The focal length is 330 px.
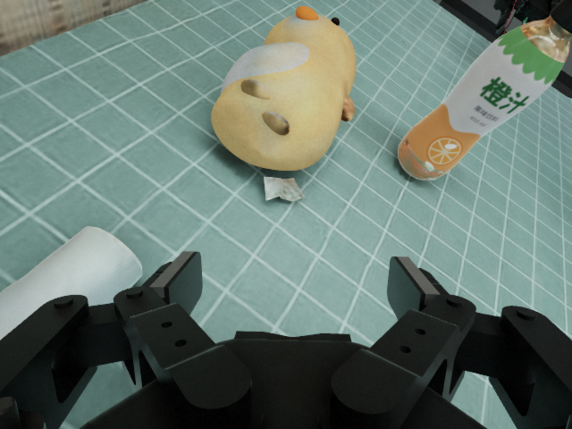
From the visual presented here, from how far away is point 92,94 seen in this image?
298 mm

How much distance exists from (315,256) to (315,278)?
2.0 cm

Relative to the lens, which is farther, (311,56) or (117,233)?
(311,56)

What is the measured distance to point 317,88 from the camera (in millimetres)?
270

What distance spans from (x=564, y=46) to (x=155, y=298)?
1.131 feet

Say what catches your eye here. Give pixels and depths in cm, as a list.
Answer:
- yellow plush toy (301, 111): 25.8 cm
- orange drink bottle (490, 88): 28.5 cm

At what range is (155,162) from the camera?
0.936 ft

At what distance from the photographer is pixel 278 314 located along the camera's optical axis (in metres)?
0.255

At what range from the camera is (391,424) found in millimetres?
54

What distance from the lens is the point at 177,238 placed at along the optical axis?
258 mm

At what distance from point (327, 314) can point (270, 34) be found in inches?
11.16

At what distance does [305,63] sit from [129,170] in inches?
6.74

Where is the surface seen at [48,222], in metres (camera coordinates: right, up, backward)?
(-0.165, -0.006, -0.232)

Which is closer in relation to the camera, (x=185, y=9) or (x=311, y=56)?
(x=311, y=56)

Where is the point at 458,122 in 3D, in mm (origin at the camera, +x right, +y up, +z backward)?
(172, 91, -320)

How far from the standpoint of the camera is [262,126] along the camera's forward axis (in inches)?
10.09

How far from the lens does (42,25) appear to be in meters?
0.326

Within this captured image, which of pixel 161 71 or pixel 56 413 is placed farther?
pixel 161 71
